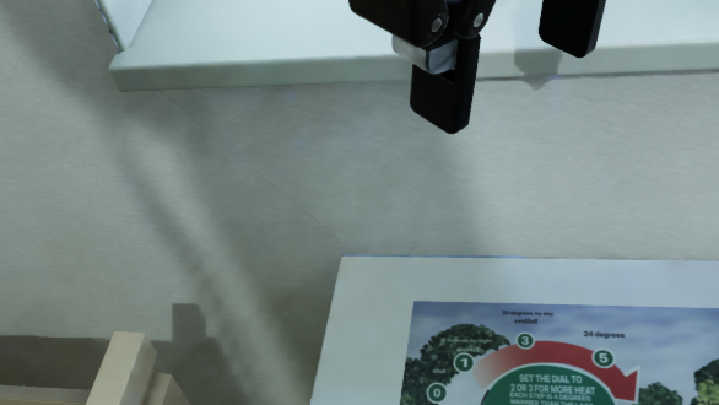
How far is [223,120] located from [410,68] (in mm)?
119

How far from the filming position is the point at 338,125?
47.4 centimetres

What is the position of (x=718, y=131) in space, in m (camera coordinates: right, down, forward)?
(0.177, -0.035, 0.438)

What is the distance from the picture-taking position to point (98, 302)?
0.649 meters

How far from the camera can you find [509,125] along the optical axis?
456mm

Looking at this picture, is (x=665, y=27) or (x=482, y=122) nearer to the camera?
(x=665, y=27)

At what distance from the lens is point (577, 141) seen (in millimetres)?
457

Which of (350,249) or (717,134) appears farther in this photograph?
(350,249)

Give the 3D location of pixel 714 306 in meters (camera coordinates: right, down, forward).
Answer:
(0.195, 0.057, 0.486)

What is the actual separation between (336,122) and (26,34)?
16.9cm

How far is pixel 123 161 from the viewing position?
523mm

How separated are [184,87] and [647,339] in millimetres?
281

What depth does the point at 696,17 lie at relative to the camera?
1.298 feet

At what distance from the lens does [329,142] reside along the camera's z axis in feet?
1.591

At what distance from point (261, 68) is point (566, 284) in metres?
0.217

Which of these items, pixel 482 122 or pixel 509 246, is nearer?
pixel 482 122

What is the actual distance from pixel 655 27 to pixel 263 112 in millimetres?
203

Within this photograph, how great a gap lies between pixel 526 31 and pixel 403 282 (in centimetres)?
18.5

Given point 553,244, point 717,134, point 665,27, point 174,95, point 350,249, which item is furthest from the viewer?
point 350,249

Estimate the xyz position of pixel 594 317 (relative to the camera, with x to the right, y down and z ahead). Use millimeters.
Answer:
(131, 64, 494)

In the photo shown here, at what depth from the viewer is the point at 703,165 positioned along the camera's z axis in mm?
456

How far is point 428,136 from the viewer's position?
1.543 ft

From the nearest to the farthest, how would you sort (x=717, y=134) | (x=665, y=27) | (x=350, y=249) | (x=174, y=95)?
1. (x=665, y=27)
2. (x=717, y=134)
3. (x=174, y=95)
4. (x=350, y=249)
